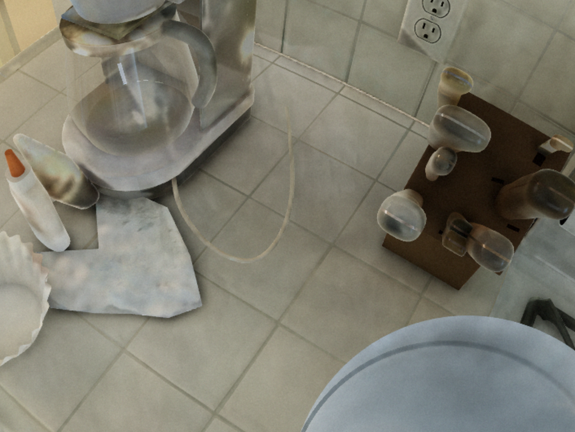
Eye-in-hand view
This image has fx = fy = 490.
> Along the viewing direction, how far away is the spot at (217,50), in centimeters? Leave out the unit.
47.8
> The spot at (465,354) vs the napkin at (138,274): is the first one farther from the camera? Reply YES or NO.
NO
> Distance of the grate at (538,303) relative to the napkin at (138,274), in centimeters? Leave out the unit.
46.1
